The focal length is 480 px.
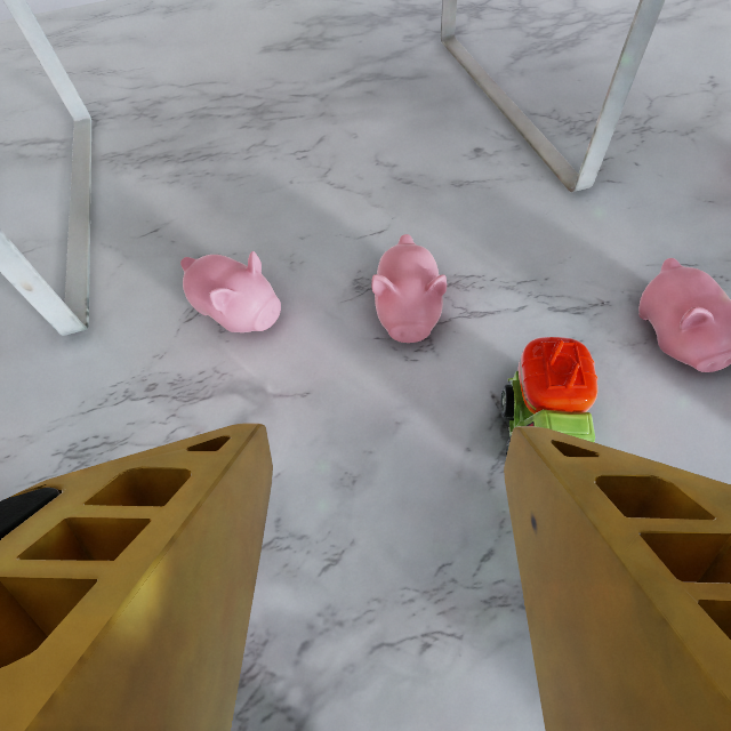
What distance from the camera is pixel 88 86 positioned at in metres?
0.376

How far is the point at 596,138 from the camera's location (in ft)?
0.806

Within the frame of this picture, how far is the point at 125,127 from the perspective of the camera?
0.340m

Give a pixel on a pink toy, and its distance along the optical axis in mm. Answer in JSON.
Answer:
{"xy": [229, 281], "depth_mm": 216}

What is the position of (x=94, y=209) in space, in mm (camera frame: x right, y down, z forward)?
(-165, -95, 292)

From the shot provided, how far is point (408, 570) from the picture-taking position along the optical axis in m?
0.171

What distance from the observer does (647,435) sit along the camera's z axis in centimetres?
19.4

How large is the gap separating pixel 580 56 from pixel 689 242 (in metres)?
0.200

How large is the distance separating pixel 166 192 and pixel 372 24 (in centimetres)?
24.9

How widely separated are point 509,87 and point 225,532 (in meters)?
0.372

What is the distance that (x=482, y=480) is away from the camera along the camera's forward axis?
0.615ft

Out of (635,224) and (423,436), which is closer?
(423,436)

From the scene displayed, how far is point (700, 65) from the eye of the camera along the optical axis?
0.343 m

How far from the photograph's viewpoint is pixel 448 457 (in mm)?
193

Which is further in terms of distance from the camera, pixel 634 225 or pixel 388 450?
pixel 634 225

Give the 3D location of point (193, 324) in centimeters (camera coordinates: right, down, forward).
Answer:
(-8.5, -2.0, 23.8)

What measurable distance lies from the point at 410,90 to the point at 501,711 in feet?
1.192

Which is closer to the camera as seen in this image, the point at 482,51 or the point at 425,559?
the point at 425,559
